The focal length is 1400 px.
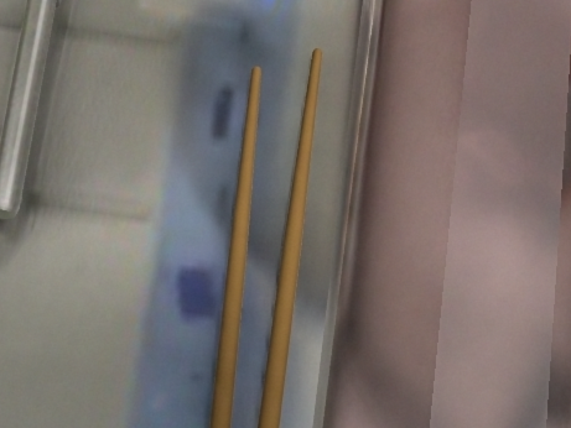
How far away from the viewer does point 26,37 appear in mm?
432

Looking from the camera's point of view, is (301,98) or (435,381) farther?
(301,98)

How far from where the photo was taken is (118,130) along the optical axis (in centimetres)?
44.4

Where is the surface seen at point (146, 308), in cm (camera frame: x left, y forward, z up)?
(4.2, 42.0, -2.8)

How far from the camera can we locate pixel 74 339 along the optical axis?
415mm

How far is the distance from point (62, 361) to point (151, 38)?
0.113 m

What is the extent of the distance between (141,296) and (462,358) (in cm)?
9.7

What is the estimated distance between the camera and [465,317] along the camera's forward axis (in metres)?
0.415

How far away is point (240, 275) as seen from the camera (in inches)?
16.61

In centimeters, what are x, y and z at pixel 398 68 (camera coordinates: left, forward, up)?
(-3.7, 45.8, 4.7)

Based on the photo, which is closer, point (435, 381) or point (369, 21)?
point (435, 381)

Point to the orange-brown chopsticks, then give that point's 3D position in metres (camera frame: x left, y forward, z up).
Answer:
(268, 426), at (0.005, 0.402, -0.061)

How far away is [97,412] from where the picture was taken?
1.332 feet

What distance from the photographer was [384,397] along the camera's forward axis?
40.8 centimetres

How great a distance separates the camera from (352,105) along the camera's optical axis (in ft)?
1.502

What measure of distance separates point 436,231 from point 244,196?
0.060 metres
